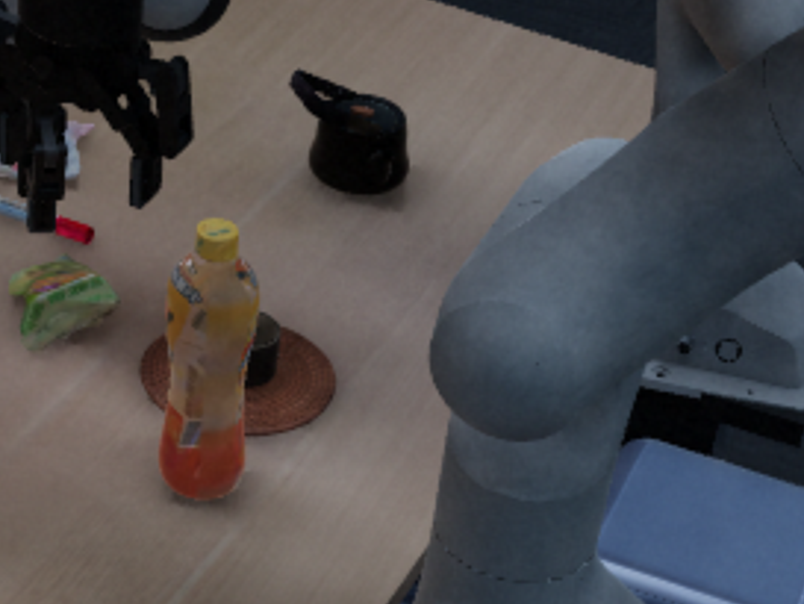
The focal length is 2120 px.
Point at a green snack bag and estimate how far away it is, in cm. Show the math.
Pixel: (51, 302)
Opposite edges: (24, 314), (102, 277)
Size in pixels = sqrt((102 - 24)^2 + (314 - 277)^2) = 86 px
Actual size: about 7.1 cm
Distance from the camera = focal length * actual size / size in pixels = 2120 * 7.1 / 86 = 175.0 cm
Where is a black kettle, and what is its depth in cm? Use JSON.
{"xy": [366, 163], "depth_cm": 197.2}
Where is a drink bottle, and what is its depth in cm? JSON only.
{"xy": [189, 434], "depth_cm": 158.0}
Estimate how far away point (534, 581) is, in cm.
136.7
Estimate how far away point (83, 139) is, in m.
2.01
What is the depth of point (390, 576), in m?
1.59
